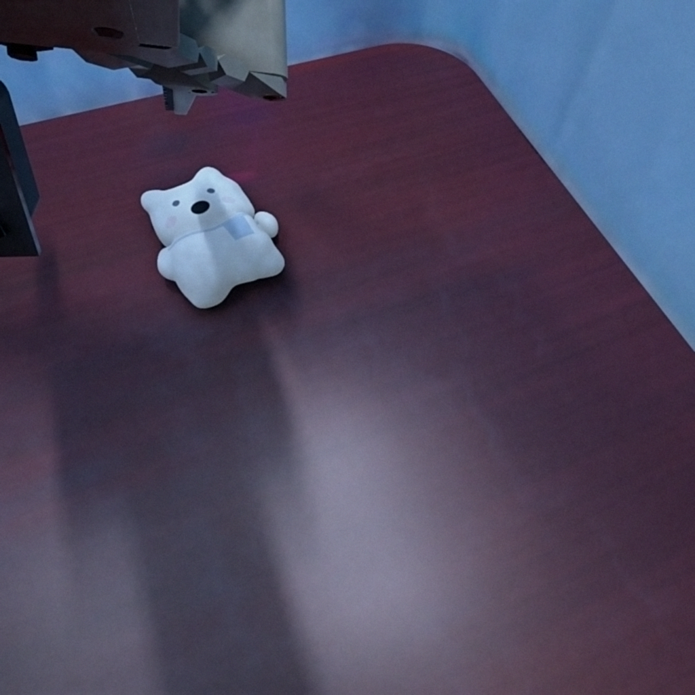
- Give the depth of the small white plush bear at [208, 248] relative to the camera. Measure in cm.
= 21
- Is the spot at [567, 503] farther from the camera than the spot at [57, 290], or is it the other way around?
= spot at [57, 290]
- Depth ordering question: the spot at [619, 280] in front of the spot at [173, 396] relative to the camera?
= No.
- Judging by depth only, is the spot at [224, 39] nearer to the viewer than the spot at [446, 380]?
= Yes.
- At what distance from the camera does the spot at [113, 208] appear, in cm?
= 25
